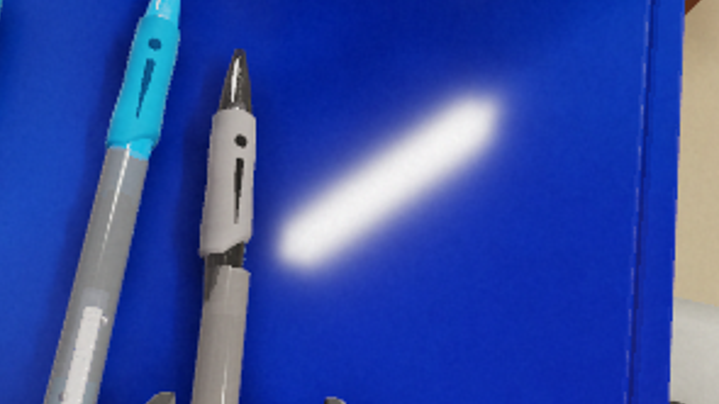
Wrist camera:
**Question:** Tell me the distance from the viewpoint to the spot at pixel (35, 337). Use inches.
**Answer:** The depth is 4.7 inches.

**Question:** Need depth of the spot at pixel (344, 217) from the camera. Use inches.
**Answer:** About 5.7 inches from the camera.

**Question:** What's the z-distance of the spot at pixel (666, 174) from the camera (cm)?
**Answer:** It's 16.5 centimetres away.

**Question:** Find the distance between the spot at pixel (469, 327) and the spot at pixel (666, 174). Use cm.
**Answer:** approx 6.9 centimetres

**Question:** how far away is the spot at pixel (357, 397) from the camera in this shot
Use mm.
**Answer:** 128 millimetres, roughly.

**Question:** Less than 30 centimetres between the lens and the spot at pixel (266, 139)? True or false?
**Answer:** true

